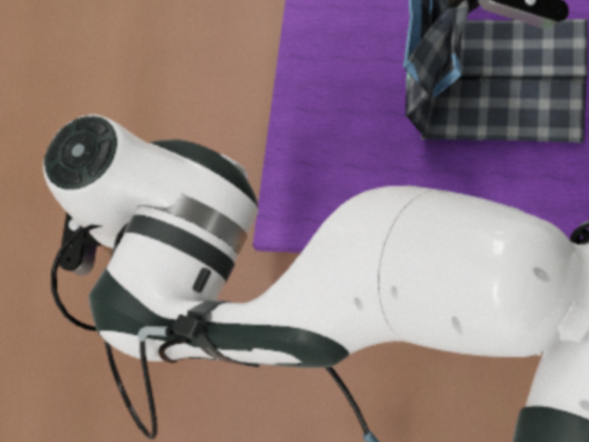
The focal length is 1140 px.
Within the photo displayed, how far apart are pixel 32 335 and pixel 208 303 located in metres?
0.795

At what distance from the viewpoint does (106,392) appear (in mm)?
1561

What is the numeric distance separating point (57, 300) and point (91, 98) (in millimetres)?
780

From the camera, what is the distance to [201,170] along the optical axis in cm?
95.3

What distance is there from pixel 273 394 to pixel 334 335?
71.4 centimetres

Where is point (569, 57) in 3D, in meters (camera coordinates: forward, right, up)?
(1.497, 0.362, 0.215)

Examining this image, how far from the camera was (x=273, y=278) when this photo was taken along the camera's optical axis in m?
1.566

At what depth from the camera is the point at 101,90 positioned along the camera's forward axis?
1.724 m

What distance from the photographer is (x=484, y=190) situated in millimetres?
1469

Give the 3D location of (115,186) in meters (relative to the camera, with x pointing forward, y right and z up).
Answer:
(0.938, -0.147, 0.028)

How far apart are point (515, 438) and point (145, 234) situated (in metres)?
0.353

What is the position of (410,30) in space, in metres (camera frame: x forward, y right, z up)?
(1.363, 0.140, 0.229)

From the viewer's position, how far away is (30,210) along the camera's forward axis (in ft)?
5.511

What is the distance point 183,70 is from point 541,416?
1.087 m

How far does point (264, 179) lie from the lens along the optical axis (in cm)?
153.8

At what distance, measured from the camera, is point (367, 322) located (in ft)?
2.613

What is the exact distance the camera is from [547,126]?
147.1cm
